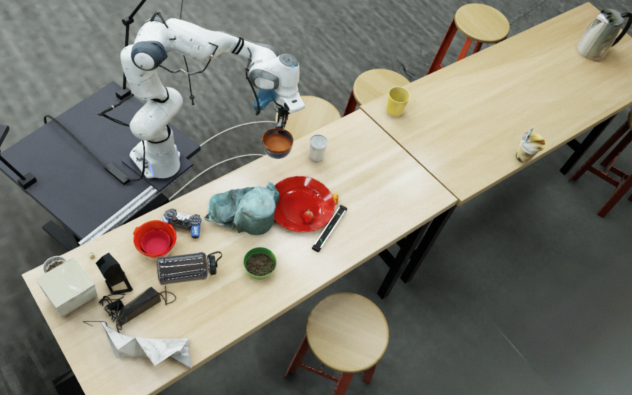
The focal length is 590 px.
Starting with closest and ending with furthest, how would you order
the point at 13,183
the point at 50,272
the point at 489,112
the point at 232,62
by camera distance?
the point at 50,272 → the point at 489,112 → the point at 13,183 → the point at 232,62

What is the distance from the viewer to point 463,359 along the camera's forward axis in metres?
3.058

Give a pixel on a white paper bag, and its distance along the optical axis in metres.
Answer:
[157, 354], 1.871 metres

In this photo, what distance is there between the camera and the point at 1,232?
10.433 ft

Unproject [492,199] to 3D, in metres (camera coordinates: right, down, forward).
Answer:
(1.095, 0.015, 3.656)

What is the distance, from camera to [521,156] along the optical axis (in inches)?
100.38

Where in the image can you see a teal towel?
(237, 206)

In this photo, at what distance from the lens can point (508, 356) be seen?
10.148 ft

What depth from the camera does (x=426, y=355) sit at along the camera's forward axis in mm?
3048

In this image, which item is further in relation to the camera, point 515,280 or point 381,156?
point 515,280

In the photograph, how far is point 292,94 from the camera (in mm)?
2138

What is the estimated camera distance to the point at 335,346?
7.736ft

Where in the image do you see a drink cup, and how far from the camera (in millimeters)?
[525, 153], 2518 millimeters

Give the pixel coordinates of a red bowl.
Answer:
[140,234]

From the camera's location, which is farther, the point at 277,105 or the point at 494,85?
the point at 494,85

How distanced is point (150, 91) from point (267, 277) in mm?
801

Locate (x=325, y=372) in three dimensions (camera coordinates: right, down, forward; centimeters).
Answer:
(4.6, 87.1, 294.4)

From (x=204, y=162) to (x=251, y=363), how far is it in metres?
1.267

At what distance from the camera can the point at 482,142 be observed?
263.0cm

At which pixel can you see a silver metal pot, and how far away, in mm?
(604, 38), 2907 mm

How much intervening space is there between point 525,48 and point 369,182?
1.240m

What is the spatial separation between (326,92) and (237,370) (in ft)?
6.428

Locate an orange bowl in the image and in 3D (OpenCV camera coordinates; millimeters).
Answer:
[281,142], at (-136, -216, 2337)
